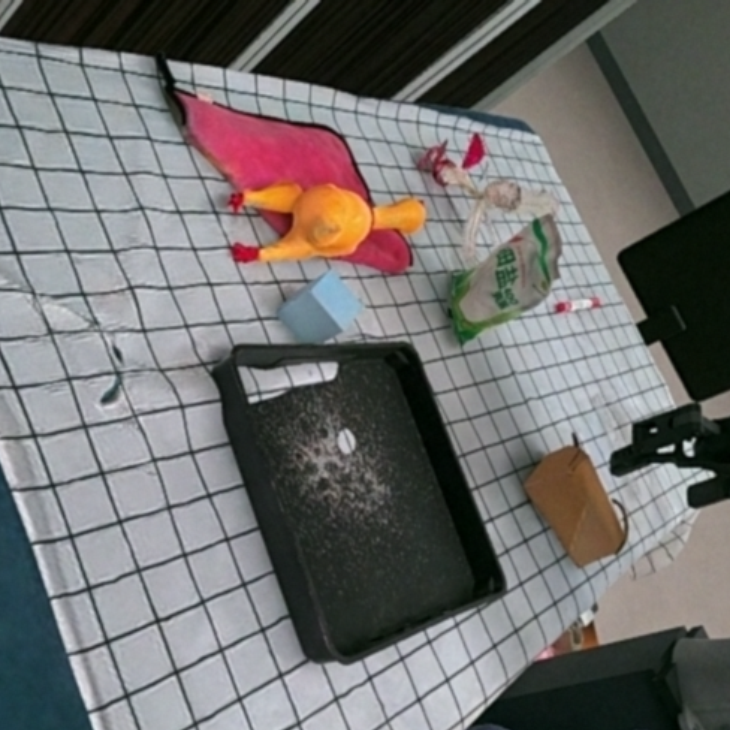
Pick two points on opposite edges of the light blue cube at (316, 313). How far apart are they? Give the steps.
Actual span ≈ 7.1 cm
Opposite edges: (293, 333), (348, 287)
Apparent span = √((348 - 293)² + (333 - 287)²) = 72 px
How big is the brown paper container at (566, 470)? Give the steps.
Actual span ≈ 14.2 cm
Opposite edges: (546, 455), (611, 554)
Apparent span = √((611 - 546)² + (554 - 455)²) = 118 px
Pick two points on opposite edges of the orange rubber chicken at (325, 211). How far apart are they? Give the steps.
Actual span ≈ 7.4 cm
Opposite edges: (324, 185), (329, 257)
Apparent span = √((329 - 324)² + (257 - 185)²) = 72 px
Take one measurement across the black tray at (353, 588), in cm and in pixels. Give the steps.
Actual span ≈ 28.3 cm
Opposite edges: (299, 344), (412, 635)
Apparent span = √((412 - 299)² + (635 - 344)²) = 312 px
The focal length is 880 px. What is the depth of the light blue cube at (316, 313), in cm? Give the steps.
Depth = focal length × actual span / apparent span = 880 × 7.1 / 72 = 86.8 cm
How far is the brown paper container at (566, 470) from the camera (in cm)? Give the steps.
Depth = focal length × actual span / apparent span = 880 × 14.2 / 118 = 105.9 cm
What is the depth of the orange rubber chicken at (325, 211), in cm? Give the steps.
Depth = focal length × actual span / apparent span = 880 × 7.4 / 72 = 90.4 cm
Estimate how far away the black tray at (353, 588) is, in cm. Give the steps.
Depth = focal length × actual span / apparent span = 880 × 28.3 / 312 = 79.8 cm
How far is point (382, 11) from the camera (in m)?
1.499
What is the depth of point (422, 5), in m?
1.534
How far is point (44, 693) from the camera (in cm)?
56.0
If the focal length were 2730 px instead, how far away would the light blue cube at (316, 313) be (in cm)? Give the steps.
Depth = focal length × actual span / apparent span = 2730 × 7.1 / 72 = 269.2 cm
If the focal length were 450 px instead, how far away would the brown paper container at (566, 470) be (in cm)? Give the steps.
Depth = focal length × actual span / apparent span = 450 × 14.2 / 118 = 54.2 cm
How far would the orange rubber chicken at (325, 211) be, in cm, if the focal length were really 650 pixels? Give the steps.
Depth = focal length × actual span / apparent span = 650 × 7.4 / 72 = 66.8 cm
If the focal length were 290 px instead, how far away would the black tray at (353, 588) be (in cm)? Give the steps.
Depth = focal length × actual span / apparent span = 290 × 28.3 / 312 = 26.3 cm
